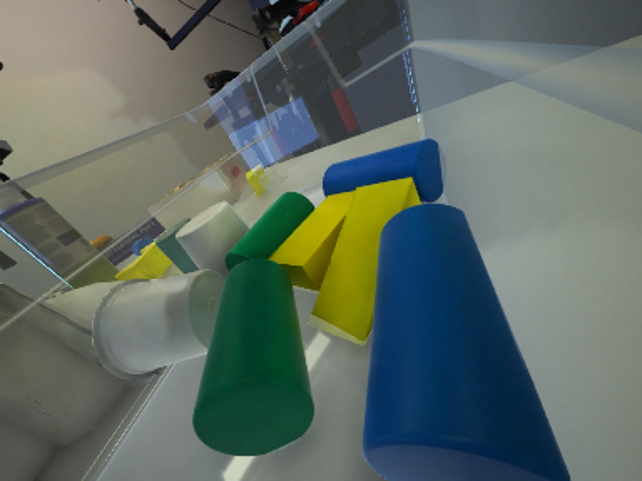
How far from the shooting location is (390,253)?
7.2 centimetres

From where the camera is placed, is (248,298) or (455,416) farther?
(248,298)

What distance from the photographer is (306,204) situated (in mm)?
162

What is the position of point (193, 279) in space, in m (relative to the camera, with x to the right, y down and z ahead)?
(-0.056, 0.017, 0.109)

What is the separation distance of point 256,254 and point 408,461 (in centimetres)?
10.2

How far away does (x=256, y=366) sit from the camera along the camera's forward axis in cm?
6.2

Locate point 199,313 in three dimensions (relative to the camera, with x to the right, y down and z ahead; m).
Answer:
(-0.053, 0.031, 0.108)

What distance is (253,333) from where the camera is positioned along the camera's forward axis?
7.1cm

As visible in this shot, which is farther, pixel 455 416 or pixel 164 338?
pixel 164 338

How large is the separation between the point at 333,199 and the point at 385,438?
12.2 cm

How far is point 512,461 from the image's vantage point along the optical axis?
3.3cm

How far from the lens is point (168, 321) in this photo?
10.1 cm

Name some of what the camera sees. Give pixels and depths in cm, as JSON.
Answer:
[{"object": "green block", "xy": [266, 383], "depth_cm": 5.9}, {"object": "blue cylinder", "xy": [460, 353], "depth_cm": 4.3}]

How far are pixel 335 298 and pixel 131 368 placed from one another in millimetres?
97

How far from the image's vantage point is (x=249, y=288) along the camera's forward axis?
9.1 cm

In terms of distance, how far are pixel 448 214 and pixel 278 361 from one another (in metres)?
0.060

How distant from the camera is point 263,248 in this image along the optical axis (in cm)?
13.1

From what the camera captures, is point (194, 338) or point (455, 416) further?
point (194, 338)
